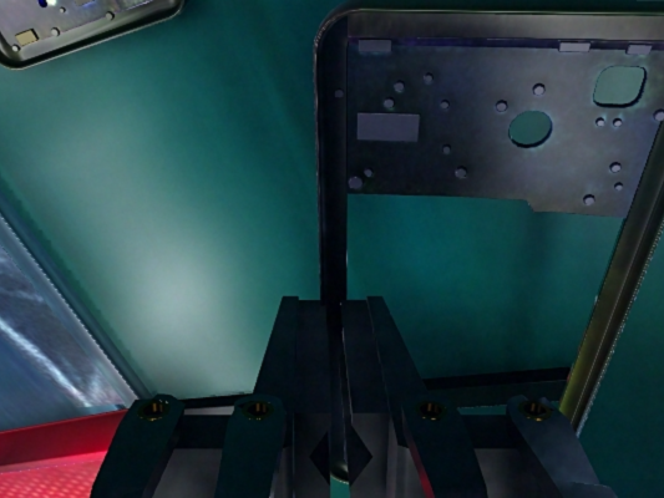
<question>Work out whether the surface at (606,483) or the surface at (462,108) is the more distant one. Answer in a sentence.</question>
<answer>That's the surface at (606,483).</answer>
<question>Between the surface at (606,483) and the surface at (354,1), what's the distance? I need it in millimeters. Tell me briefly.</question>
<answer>Roughly 285 mm in a straight line.</answer>
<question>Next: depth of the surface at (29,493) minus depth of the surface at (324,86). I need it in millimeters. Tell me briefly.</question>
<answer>Around 239 mm deeper.</answer>
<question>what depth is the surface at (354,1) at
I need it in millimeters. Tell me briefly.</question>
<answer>Somewhere near 124 mm.</answer>
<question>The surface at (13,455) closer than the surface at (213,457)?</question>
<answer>No</answer>
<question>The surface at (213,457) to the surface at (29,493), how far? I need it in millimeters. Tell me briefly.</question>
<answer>Estimated: 327 mm.</answer>
